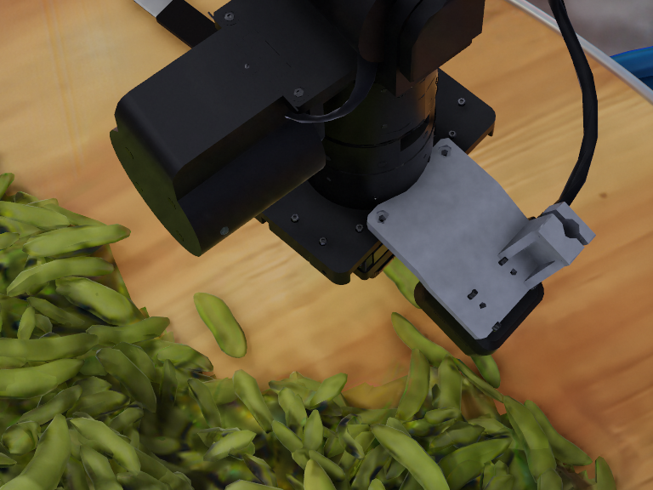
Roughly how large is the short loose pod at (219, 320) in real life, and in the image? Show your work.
Actual span ≈ 3.9 cm
Opposite edges: (201, 292), (243, 356)
Span in the image = √((243 - 201)² + (356 - 292)²) = 77 px
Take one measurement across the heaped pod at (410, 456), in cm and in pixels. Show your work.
Actual span ≈ 1.2 cm
Opposite edges: (402, 465), (421, 446)
Span in the image = √((421 - 402)² + (465 - 446)²) = 27 px
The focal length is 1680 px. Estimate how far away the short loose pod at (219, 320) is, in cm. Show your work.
Distance from the camera = focal length × actual span / span in the image = 1680 × 3.9 / 77 = 85.1 cm
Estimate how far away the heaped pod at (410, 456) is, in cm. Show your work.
Distance from the camera = focal length × actual span / span in the image = 1680 × 1.2 / 27 = 74.7 cm
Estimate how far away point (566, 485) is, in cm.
75.9
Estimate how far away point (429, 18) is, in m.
0.545
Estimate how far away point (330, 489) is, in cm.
72.6
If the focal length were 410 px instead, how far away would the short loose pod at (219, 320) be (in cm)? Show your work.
Distance from the camera = focal length × actual span / span in the image = 410 × 3.9 / 77 = 20.8 cm
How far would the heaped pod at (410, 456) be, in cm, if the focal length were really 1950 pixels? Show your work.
Distance from the camera = focal length × actual span / span in the image = 1950 × 1.2 / 27 = 86.7 cm
